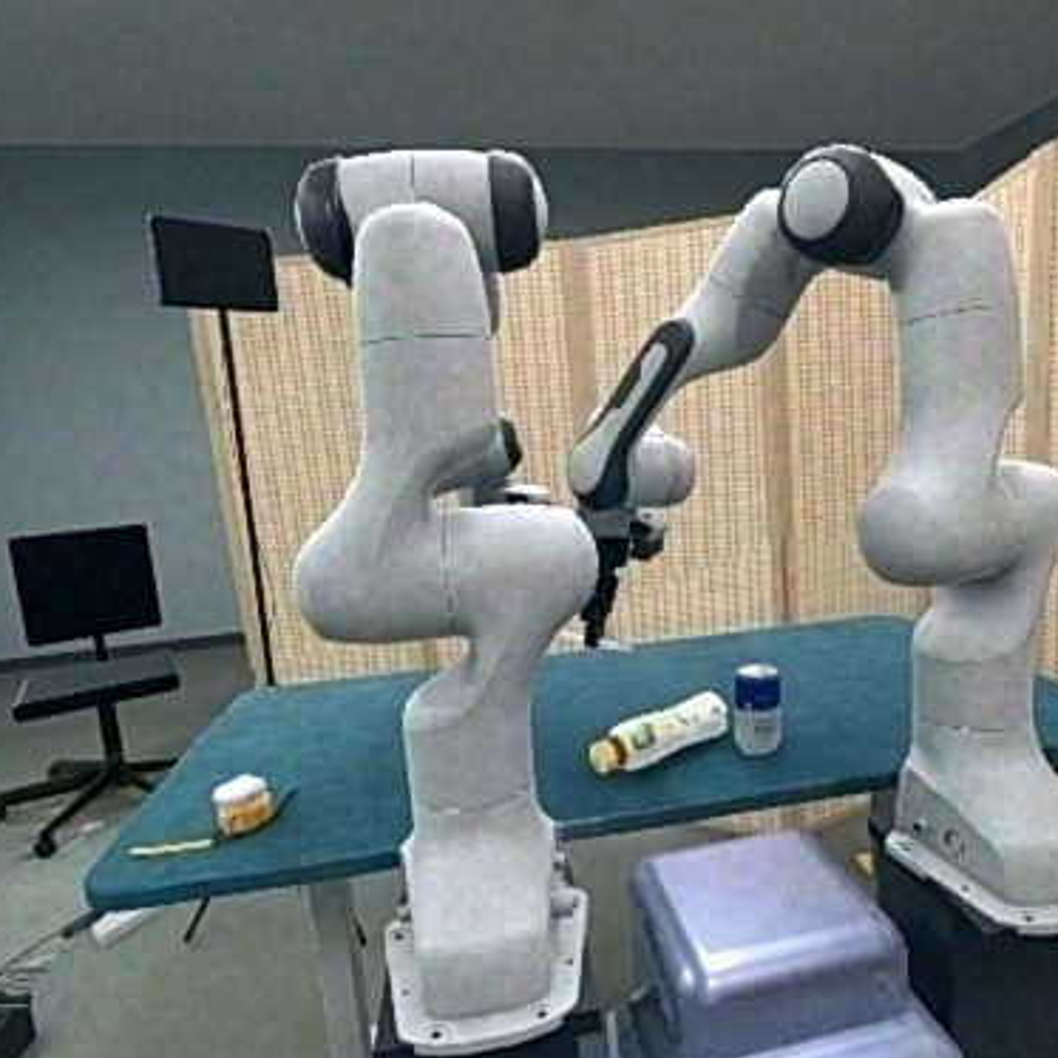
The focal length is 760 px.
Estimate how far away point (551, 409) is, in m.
2.122
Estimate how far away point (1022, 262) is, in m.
1.673
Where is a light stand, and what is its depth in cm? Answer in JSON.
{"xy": [211, 279], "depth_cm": 174.6}
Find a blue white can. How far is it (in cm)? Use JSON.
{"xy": [758, 730], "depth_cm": 104.2}
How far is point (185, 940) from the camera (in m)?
1.934
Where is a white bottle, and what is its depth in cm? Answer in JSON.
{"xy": [693, 721], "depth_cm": 107.8}
